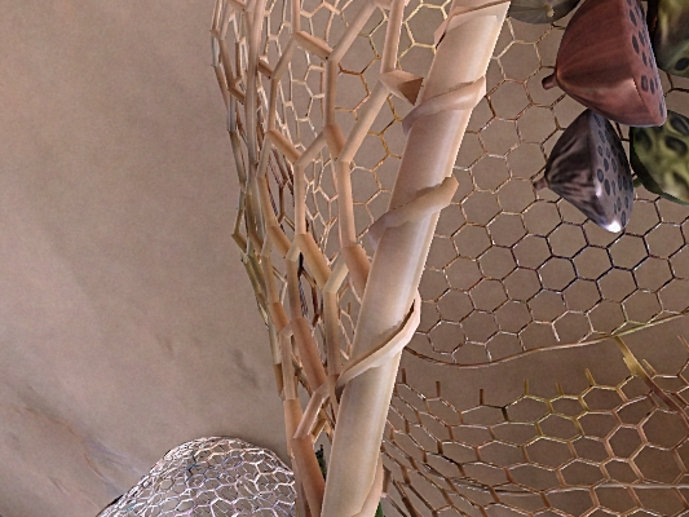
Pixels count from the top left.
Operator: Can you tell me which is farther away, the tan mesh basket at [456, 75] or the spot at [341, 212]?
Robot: The more distant is the spot at [341, 212].
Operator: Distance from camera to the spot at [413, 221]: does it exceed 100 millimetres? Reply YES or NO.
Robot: NO
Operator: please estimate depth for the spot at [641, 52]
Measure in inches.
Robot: The spot at [641, 52] sits about 16.4 inches away.
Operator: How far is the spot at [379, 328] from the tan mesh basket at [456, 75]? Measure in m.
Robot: Estimated: 0.033 metres.
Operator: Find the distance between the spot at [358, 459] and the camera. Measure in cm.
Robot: It's about 8.1 centimetres away.
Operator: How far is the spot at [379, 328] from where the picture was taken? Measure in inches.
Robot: I'd say 3.0 inches.
